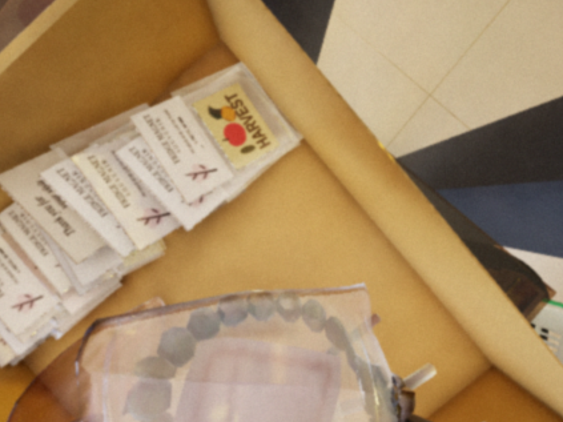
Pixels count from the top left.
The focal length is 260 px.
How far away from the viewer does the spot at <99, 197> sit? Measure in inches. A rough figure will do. Estimated at 5 in.
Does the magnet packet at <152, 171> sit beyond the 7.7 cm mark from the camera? Yes
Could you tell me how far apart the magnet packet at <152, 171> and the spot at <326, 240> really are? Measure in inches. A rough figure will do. Around 5 in, point to point.
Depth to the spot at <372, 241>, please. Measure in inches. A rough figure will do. 7 in or so.
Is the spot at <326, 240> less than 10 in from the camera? Yes
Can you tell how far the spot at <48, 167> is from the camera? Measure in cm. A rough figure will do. 14 cm.
